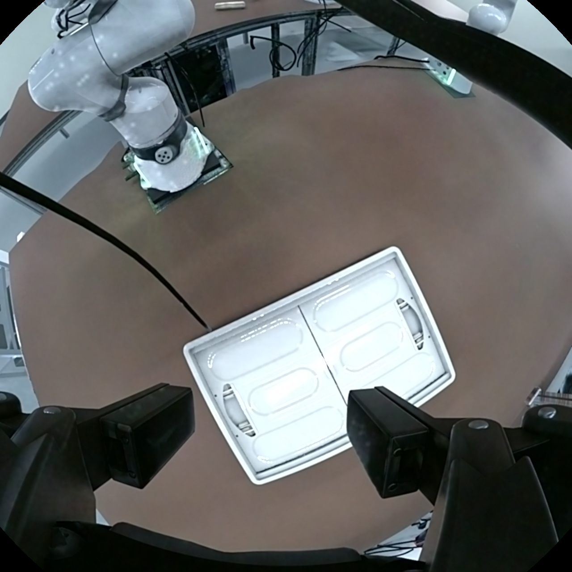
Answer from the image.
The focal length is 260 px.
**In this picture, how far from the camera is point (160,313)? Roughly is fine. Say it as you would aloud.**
forty-six centimetres

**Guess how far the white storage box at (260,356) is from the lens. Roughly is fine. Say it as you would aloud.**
forty-two centimetres

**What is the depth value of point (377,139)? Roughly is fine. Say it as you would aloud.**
fifty-four centimetres

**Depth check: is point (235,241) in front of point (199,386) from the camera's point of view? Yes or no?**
no

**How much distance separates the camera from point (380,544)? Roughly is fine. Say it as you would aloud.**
thirty-six centimetres

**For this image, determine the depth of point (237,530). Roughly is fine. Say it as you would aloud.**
thirty-eight centimetres

